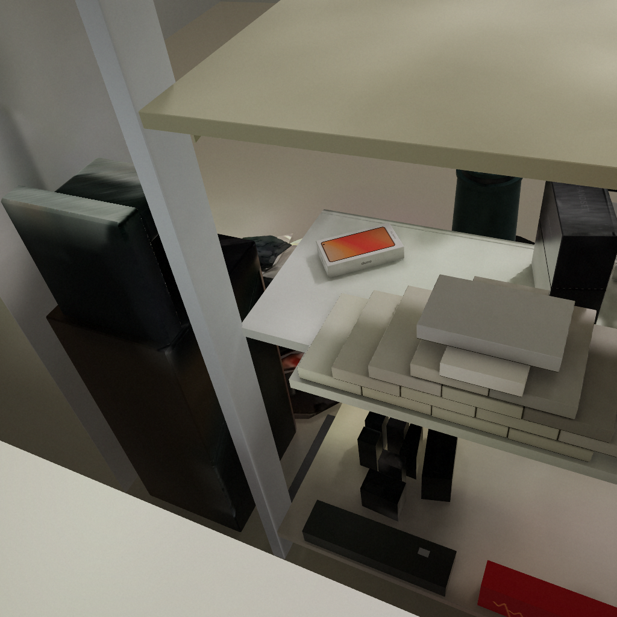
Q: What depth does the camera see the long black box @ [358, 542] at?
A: 134.1 cm
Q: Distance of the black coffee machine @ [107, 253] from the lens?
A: 99.7 cm
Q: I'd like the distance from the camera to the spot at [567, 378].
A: 77.0 cm
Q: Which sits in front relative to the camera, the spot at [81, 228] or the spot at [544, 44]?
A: the spot at [544, 44]
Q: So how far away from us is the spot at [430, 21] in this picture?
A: 79.9 cm
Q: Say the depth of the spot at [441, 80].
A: 67.2 cm
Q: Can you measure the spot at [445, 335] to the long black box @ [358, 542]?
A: 73.8 cm
